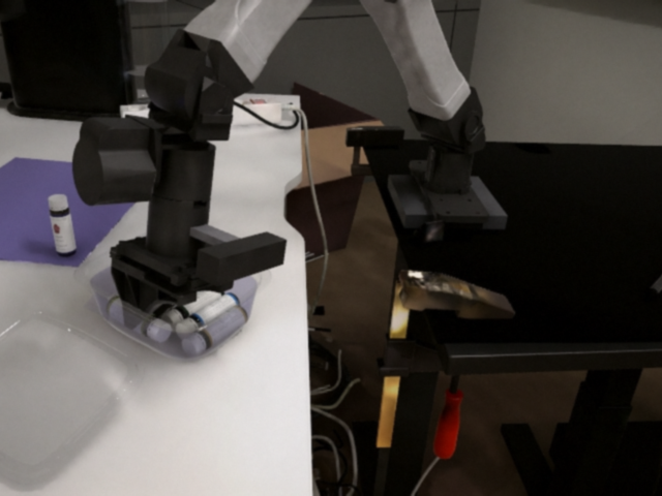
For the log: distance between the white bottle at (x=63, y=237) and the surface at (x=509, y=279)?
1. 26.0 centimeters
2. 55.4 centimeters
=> 2.
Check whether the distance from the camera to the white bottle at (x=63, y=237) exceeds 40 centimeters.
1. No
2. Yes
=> 2.
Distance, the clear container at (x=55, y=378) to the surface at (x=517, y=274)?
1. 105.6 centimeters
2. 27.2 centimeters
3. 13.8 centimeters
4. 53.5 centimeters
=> 4.
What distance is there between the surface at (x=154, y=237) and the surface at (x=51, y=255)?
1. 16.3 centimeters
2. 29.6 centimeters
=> 2.
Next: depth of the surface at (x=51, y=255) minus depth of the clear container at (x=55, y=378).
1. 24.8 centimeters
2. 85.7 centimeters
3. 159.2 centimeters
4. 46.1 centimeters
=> 1.
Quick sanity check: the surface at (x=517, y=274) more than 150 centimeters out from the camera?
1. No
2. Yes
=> 1.
